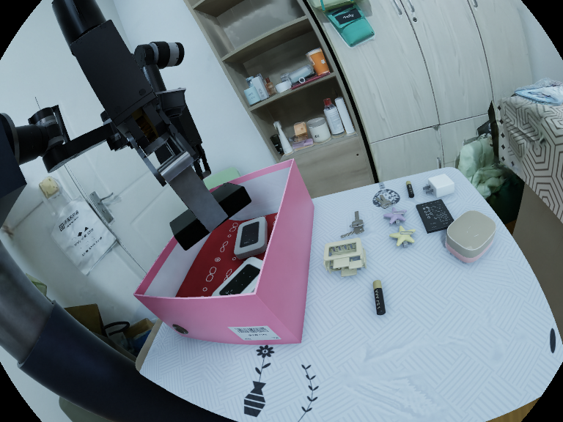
The estimated depth of the thin black rectangular slab seen at [438, 211] from the camera is 27.3 cm.
Relative to the camera, the white wifi router seen at [246, 245] sits at a depth of 35.9 cm.
Of the yellow star clip seen at [403, 238] and the spot at [526, 254], the more remote from the camera is the spot at [526, 254].
The z-distance from the camera to the rounded case seen at [462, 240] is 19.3 cm.
The pink box seen at [272, 314] appears at a camera distance of 18.1 cm.
In this photo, of the spot at [108, 137] and the spot at [249, 321], the one closer to the camera is the spot at [249, 321].
Along the depth axis, the spot at [293, 195] lies beyond the spot at [325, 257] by 5.1 cm.
